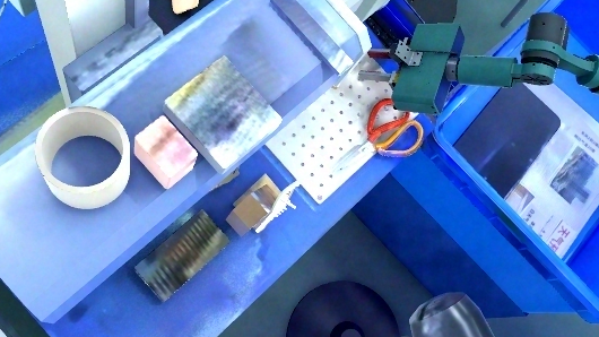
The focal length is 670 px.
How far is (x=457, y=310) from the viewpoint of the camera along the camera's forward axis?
1002 mm

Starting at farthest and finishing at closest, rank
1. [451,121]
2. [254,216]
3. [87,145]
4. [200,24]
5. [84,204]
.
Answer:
[451,121] > [254,216] > [200,24] > [87,145] > [84,204]

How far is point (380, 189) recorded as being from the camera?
1.671 m

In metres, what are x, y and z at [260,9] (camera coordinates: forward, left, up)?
(0.777, 0.046, 0.186)

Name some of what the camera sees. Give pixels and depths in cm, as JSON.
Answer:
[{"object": "dark ridged block", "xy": [164, 282], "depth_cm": 102.1}, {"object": "beige tape roll", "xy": [102, 128], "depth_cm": 66.2}, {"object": "printed sheet", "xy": [571, 155], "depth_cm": 169.4}, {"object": "grey rectangular block", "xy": [224, 123], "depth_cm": 70.1}, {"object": "wooden stand", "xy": [254, 199], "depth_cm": 97.6}]

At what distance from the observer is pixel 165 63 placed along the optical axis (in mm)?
733

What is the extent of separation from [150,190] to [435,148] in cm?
72.6

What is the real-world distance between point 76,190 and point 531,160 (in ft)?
4.296

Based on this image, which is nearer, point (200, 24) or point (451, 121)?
point (200, 24)

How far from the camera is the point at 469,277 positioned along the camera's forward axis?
1.648m

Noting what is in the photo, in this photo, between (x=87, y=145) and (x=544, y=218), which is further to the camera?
(x=544, y=218)

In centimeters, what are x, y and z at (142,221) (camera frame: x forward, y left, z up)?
(69.5, 16.4, -5.5)

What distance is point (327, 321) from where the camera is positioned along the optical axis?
178.6cm

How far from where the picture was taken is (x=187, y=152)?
656 mm

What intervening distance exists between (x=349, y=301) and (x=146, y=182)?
121.2cm

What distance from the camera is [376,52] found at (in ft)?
3.749

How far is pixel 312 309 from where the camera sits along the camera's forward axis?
1.794 meters

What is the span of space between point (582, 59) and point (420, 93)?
0.800 ft
